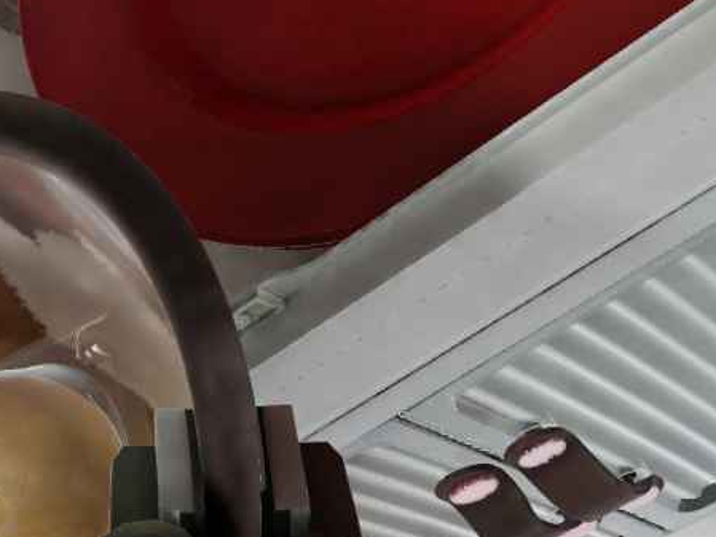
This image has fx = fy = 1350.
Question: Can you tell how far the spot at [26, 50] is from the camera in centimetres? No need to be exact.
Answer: roughly 42 centimetres

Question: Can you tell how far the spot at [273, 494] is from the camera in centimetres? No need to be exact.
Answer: roughly 18 centimetres

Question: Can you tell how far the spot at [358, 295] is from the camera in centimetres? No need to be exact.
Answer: roughly 31 centimetres

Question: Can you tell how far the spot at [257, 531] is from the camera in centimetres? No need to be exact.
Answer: roughly 18 centimetres

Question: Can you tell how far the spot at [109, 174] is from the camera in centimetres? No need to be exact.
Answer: roughly 22 centimetres

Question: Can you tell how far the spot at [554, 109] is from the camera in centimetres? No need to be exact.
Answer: roughly 30 centimetres

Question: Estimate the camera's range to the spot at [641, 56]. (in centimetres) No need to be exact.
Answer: roughly 29 centimetres

